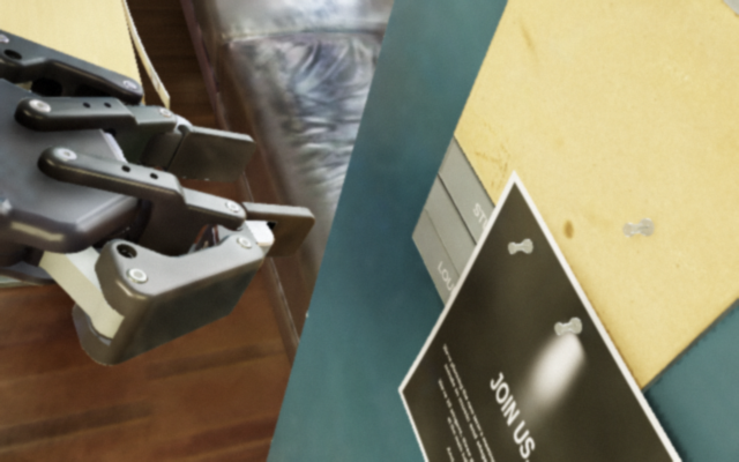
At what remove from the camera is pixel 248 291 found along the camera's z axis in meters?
1.96

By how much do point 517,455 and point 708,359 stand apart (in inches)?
6.83

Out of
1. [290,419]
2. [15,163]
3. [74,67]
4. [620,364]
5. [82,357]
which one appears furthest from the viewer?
[82,357]

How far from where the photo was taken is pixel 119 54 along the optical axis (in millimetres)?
1332

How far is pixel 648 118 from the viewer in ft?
1.13

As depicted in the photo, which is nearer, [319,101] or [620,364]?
[620,364]

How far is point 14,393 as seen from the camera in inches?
64.17

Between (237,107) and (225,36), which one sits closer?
(237,107)

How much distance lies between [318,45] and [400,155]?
4.758ft

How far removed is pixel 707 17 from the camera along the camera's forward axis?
12.11 inches

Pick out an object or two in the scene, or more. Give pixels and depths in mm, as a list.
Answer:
- clear push pin (643, 226): 349 mm

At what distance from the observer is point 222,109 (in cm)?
212.1

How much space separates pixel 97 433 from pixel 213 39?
3.830 feet

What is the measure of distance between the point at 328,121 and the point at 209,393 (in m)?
0.73

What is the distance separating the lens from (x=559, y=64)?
15.84 inches

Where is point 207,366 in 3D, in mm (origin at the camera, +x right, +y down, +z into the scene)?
(-411, 344, 1782)

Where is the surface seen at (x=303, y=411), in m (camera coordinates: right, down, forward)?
(-0.100, 0.272, 1.057)

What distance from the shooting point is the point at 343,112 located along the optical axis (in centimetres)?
178.1
